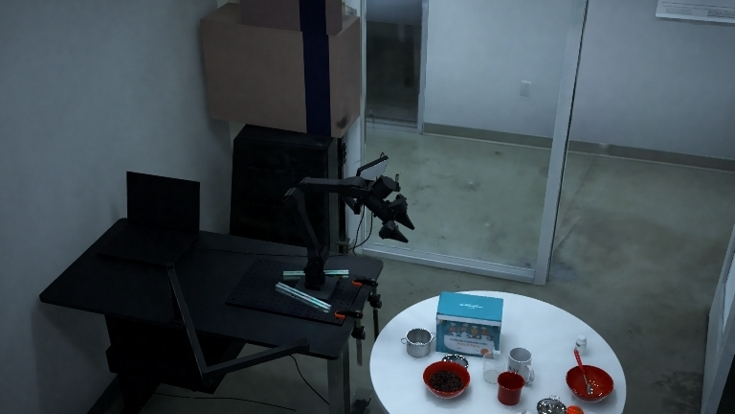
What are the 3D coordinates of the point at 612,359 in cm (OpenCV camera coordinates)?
(89.7, 55.8, 295.2)

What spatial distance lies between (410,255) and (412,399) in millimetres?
2009

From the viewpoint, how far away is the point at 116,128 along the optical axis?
11.443ft

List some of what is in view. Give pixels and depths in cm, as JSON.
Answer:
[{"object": "teal box", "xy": [472, 334], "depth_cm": 291.5}, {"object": "red bowl", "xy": [600, 390], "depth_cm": 280.4}, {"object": "clear measuring cup", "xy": [490, 359], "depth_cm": 287.3}, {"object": "cardboard box", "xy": [275, 85], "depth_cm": 403.6}, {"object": "red mug", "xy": [510, 395], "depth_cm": 272.0}, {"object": "laptop", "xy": [174, 228], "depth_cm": 340.5}]

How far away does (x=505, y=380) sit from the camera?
109.80 inches

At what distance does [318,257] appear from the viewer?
2929 millimetres

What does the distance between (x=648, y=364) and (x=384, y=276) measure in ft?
4.89

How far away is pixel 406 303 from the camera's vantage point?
442.2 cm

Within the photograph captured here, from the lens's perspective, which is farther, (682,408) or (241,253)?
(682,408)

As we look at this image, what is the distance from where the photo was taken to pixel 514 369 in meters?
2.82

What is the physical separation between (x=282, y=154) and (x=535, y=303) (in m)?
1.52

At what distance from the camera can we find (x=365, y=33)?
4177 mm

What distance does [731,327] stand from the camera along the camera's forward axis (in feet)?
10.81

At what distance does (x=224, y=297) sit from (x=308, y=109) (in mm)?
1322

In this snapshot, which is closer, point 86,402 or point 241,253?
point 241,253

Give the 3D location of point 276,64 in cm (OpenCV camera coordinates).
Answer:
(-45.0, -69.9, 397.5)

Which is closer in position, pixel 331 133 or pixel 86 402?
pixel 86 402

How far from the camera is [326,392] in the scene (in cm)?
383.4
